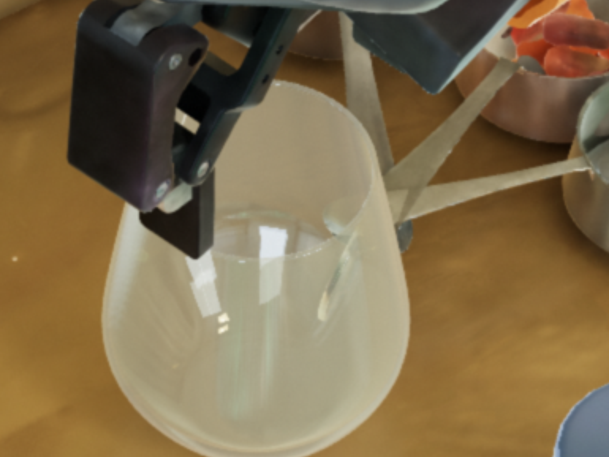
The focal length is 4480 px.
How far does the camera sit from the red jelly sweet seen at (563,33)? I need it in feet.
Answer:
4.7 feet
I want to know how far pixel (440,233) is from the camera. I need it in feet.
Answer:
4.6 feet
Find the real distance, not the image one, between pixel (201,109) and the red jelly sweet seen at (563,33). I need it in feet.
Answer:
0.8 feet
